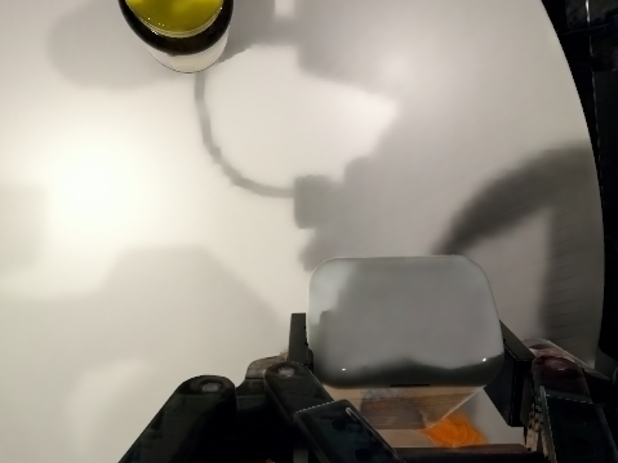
Relative to the camera, pixel (244, 71) sits at a depth of 29.0 cm.
The distance between the lens and pixel (118, 234) is 29.5 cm.
The depth of the small container seen at (359, 312) is 13.3 cm.
The distance between the camera and pixel (12, 323) comes out to 29.4 cm.
